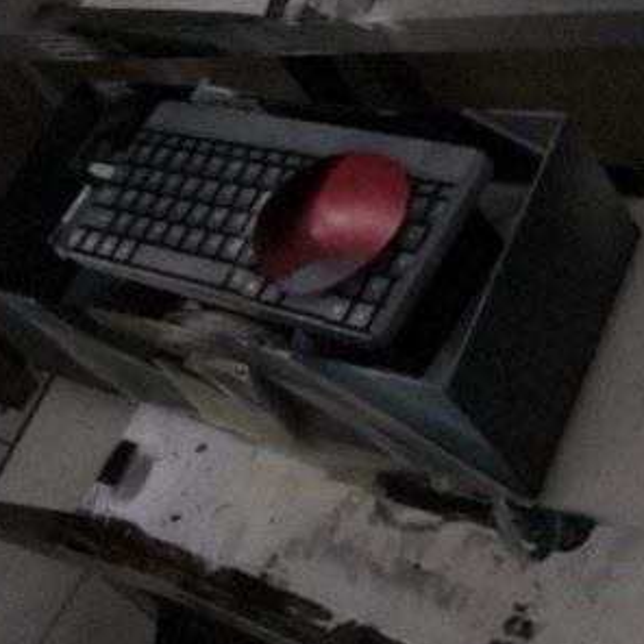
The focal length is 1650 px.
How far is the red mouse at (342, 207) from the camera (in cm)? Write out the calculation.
Physical size ≈ 10.0 cm
Edge pixels: (269, 281), (392, 158)
Size in pixels = √((392 - 269)² + (281 - 158)²) = 174 px
Distance = focal length × physical size / size in pixels = 1650 × 10.0 / 174 = 94.8 cm
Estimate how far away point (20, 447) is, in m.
1.20
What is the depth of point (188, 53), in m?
1.14
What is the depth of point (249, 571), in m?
1.00
